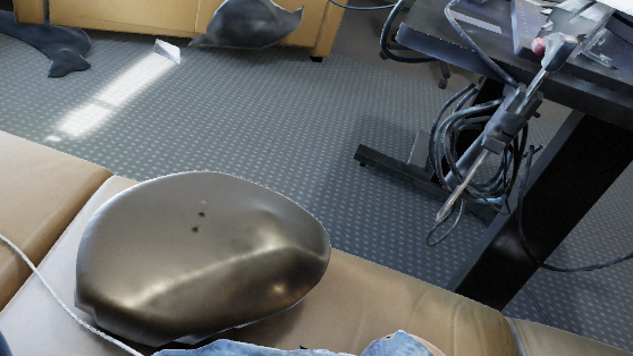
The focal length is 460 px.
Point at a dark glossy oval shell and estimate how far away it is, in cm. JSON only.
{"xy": [157, 265], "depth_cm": 43.7}
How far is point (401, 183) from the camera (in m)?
1.64
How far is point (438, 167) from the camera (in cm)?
58.4
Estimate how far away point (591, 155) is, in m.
0.60
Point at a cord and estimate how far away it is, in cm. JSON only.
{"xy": [499, 70], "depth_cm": 51.5}
